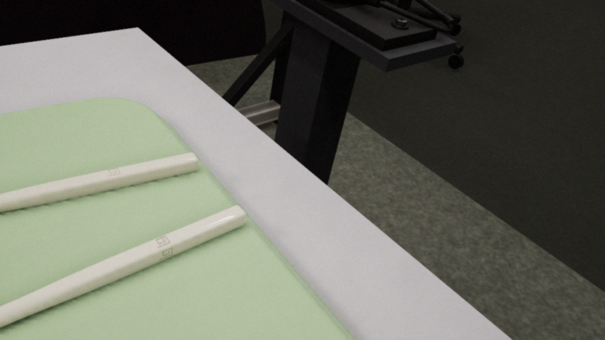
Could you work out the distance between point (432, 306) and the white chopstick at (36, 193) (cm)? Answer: 17.8
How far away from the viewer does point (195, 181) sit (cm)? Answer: 26.0
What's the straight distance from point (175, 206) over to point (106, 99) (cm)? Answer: 9.7
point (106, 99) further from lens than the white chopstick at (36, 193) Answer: yes
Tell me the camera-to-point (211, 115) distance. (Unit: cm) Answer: 33.4
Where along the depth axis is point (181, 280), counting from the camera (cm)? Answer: 21.1
